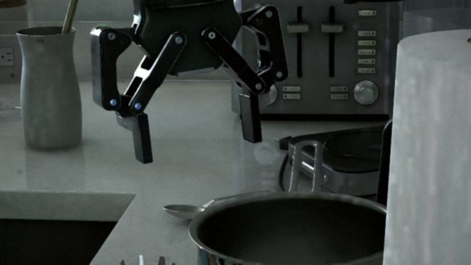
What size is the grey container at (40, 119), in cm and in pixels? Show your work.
Actual size: about 17.8 cm
Edge pixels: (46, 26), (53, 149)
Apparent size = sqrt((53 - 46)^2 + (149 - 26)^2) = 123 px
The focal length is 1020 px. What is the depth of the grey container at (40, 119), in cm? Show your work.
Depth = focal length * actual size / apparent size = 1020 * 17.8 / 123 = 147.6 cm
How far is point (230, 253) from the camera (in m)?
0.878
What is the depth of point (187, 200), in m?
1.202
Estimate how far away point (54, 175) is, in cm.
130.6
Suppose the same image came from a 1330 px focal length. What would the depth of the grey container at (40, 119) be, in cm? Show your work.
Depth = focal length * actual size / apparent size = 1330 * 17.8 / 123 = 192.5 cm
